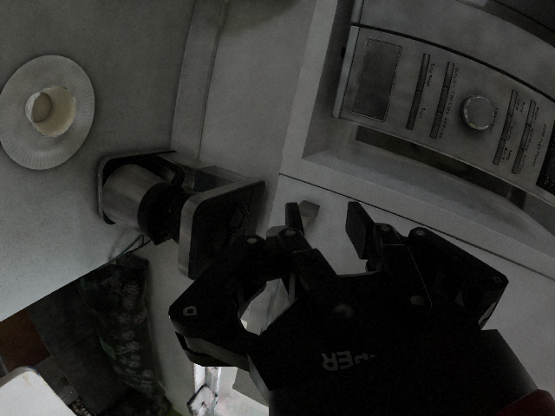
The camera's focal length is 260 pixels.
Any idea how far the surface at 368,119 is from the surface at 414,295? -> 169 mm
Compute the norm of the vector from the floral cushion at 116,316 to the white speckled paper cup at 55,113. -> 943 mm
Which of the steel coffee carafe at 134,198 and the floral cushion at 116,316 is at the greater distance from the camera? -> The floral cushion
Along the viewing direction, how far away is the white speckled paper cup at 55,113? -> 356 mm
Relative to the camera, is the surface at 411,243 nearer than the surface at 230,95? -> Yes
